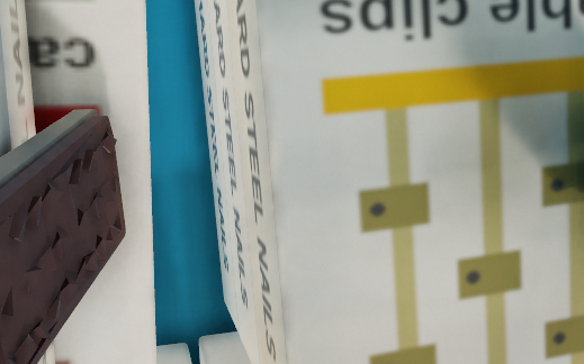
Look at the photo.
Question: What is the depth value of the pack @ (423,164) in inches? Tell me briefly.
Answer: I'd estimate 3.9 inches.

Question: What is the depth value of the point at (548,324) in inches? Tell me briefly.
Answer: I'd estimate 4.2 inches.

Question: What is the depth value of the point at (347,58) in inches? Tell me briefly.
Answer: I'd estimate 3.7 inches.

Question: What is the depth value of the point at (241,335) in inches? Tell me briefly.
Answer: I'd estimate 5.7 inches.

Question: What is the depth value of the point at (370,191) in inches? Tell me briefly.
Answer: I'd estimate 3.8 inches.

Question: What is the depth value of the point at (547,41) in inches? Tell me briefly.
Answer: I'd estimate 3.9 inches.

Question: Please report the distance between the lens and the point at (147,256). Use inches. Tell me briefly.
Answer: About 4.6 inches.

